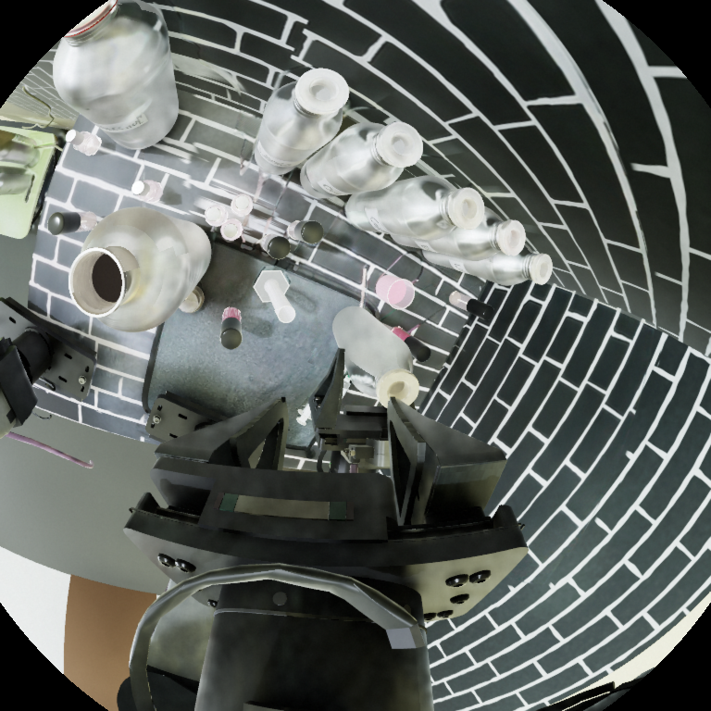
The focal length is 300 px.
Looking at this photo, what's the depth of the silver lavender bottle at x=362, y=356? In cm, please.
26.0cm.
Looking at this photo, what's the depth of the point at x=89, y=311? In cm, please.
11.6cm.
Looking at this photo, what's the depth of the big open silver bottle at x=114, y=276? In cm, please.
19.6cm.
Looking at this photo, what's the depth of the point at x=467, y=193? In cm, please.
19.6cm.
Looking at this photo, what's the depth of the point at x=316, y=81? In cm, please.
13.1cm.
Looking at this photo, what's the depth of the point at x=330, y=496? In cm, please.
6.5cm.
